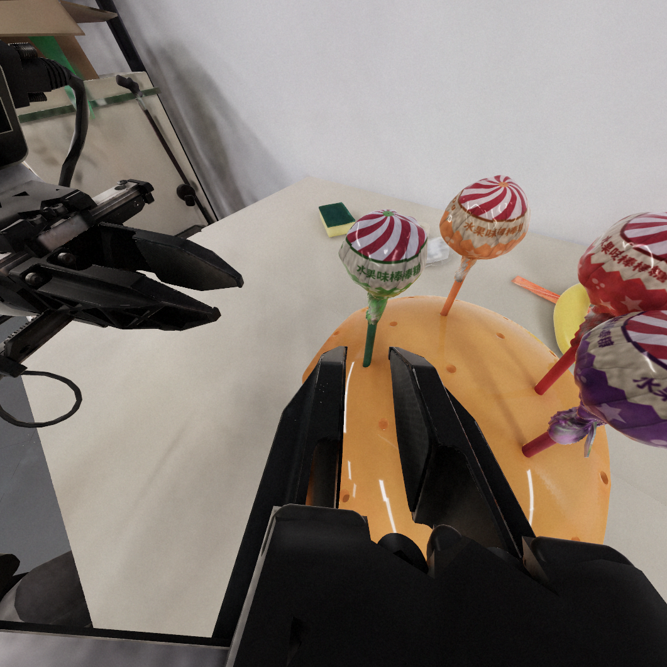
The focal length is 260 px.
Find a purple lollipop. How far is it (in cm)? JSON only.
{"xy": [659, 372], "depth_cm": 4.5}
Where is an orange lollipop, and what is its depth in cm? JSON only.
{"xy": [503, 218], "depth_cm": 7.9}
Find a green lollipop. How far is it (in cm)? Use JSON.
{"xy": [366, 254], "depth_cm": 7.2}
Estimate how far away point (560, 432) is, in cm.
7.4
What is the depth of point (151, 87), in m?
0.82
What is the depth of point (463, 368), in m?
0.12
